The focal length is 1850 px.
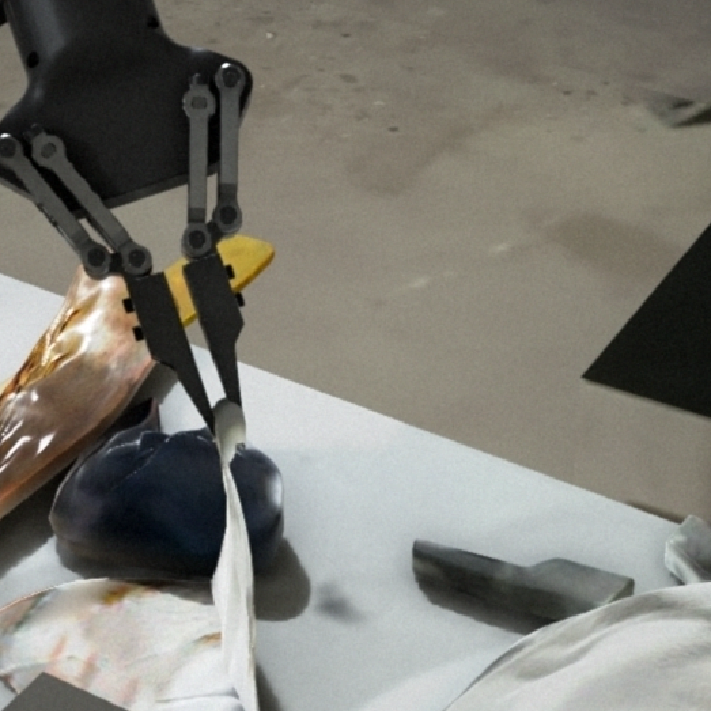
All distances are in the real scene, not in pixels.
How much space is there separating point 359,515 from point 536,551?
74 mm

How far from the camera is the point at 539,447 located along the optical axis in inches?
88.01

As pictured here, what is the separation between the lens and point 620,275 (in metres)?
2.550

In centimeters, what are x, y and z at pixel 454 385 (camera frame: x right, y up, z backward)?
(12.6, -3.8, -234.4)

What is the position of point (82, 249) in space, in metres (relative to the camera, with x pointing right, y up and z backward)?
(-0.091, 0.035, -0.616)

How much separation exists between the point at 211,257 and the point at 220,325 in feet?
0.076

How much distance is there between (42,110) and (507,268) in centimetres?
197.7

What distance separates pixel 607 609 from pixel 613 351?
144.6 centimetres

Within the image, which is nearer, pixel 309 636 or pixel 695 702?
pixel 695 702

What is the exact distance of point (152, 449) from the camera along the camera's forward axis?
28.58 inches

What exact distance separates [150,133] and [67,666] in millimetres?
198

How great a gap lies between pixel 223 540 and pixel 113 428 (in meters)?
0.114

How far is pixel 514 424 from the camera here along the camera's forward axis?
2274mm

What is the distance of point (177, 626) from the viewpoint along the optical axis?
2.258 feet

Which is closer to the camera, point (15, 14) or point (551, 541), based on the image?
point (15, 14)

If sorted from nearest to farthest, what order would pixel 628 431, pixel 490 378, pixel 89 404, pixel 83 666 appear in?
pixel 83 666, pixel 89 404, pixel 628 431, pixel 490 378

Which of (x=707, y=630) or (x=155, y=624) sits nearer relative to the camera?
(x=707, y=630)

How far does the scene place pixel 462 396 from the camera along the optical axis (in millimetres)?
2325

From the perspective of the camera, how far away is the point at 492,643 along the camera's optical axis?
0.686 meters

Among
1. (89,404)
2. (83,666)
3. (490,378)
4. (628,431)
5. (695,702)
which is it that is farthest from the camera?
(490,378)

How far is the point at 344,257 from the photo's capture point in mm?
2598

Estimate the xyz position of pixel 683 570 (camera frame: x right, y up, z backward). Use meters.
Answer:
(0.126, -0.083, -0.707)

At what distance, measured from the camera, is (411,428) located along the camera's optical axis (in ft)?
2.613
